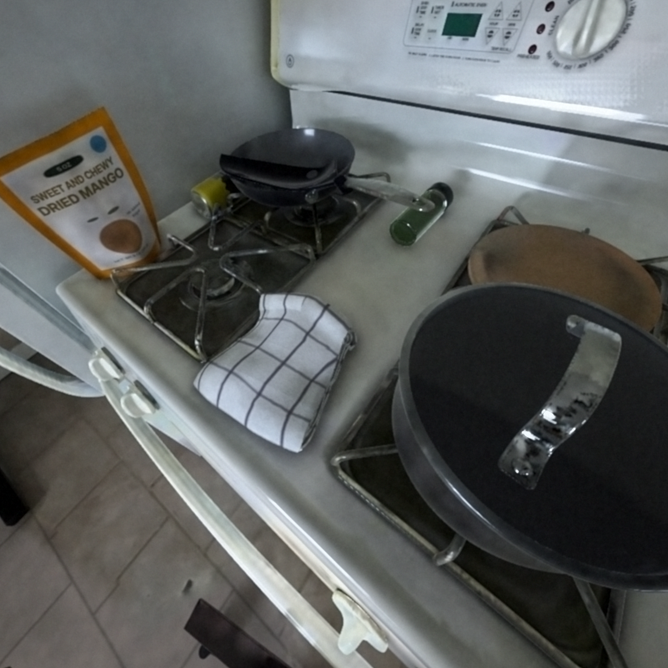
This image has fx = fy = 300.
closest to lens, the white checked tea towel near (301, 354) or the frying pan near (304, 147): white checked tea towel
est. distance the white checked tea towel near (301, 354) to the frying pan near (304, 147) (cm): 42.5
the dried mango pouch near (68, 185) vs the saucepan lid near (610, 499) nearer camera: saucepan lid
